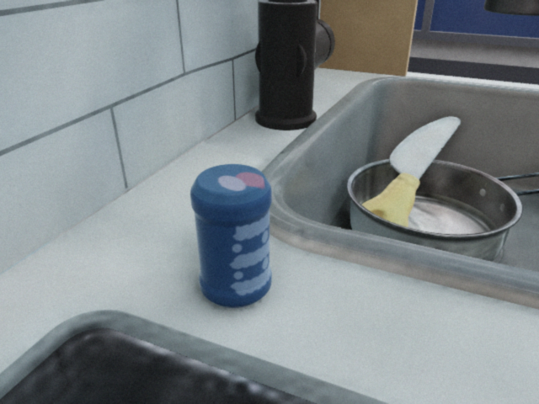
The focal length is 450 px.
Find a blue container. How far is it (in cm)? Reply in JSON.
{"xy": [237, 249], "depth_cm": 11.7}
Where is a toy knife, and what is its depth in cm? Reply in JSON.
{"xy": [415, 160], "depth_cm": 29.9}
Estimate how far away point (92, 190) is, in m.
0.170
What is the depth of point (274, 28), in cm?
23.0
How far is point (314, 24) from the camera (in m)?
0.237
